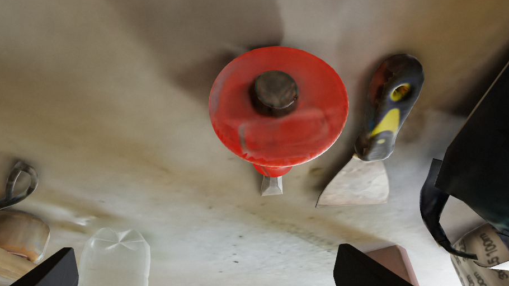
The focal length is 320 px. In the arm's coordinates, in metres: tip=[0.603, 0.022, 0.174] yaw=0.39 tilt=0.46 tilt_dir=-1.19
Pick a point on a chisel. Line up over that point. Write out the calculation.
Chisel: pixel (306, 108)
Going straight down, the gripper lands at: (206, 26)
Offset right in the picture ~ 0.055 m
Offset up in the picture ~ -0.017 m
Picture right, in the arm's axes = (cos(yaw), sin(yaw)) = (cos(0.39), sin(0.39)) = (0.925, 0.380)
Picture up, in the arm's axes = (-sin(yaw), cos(yaw)) = (-0.380, 0.925)
Move = offset right * picture right + offset up * picture up = 0.055 * (0.925, 0.380) + (-0.017) * (-0.380, 0.925) = (0.057, 0.005) m
Target = tip + move = (0.603, 0.022) + (0.057, 0.005) = (0.660, 0.027) m
Length of the move = sqrt(0.057**2 + 0.005**2) = 0.057 m
Already lined up (within 0.02 m)? 0.057 >= 0.02, so no
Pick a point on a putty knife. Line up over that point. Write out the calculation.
Putty knife: pixel (402, 72)
Going straight down, the gripper lands at: (206, 26)
Offset right in the picture ~ 0.123 m
Offset up in the picture ~ -0.019 m
Picture right, in the arm's axes = (cos(yaw), sin(yaw)) = (cos(0.39), sin(0.39)) = (0.925, 0.380)
Picture up, in the arm's axes = (-sin(yaw), cos(yaw)) = (-0.380, 0.925)
Move = offset right * picture right + offset up * picture up = 0.123 * (0.925, 0.380) + (-0.019) * (-0.380, 0.925) = (0.121, 0.029) m
Target = tip + move = (0.603, 0.022) + (0.121, 0.029) = (0.724, 0.051) m
Length of the move = sqrt(0.121**2 + 0.029**2) = 0.124 m
Already lined up (within 0.02 m)? 0.124 >= 0.02, so no
